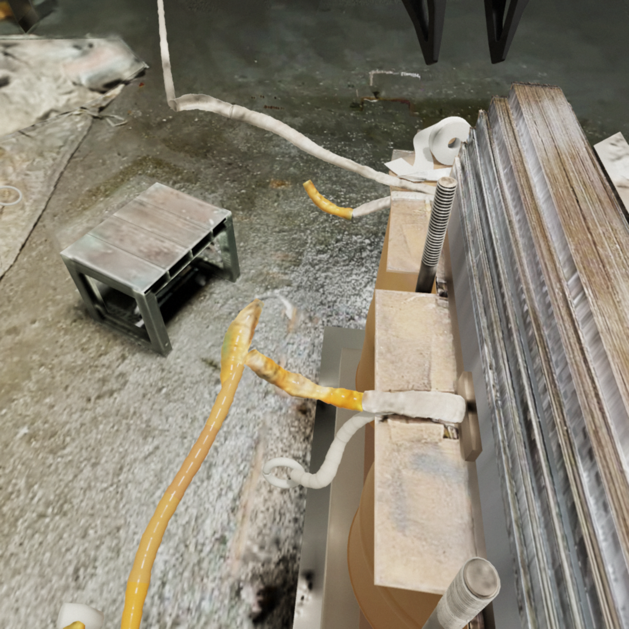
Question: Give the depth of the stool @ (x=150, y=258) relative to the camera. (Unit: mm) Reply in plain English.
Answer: The camera is 800 millimetres from the stool @ (x=150, y=258).

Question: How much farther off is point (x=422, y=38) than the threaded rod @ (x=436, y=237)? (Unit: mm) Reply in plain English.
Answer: Close to 61 millimetres.

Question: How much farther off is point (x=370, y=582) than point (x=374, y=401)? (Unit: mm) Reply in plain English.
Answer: Point (x=370, y=582) is farther by 141 millimetres.

